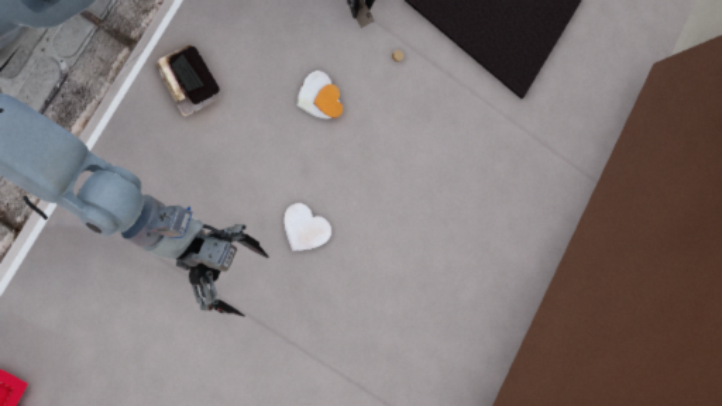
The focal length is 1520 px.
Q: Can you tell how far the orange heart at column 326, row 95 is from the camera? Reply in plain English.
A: The orange heart at column 326, row 95 sits about 2.69 meters away.
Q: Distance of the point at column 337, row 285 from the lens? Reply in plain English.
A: Approximately 2.65 meters.
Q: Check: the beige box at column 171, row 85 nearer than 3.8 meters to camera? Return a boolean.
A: True
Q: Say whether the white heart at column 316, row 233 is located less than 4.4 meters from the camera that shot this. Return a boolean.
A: True
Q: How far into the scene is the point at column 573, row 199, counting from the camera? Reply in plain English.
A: Roughly 2.89 meters from the viewpoint.
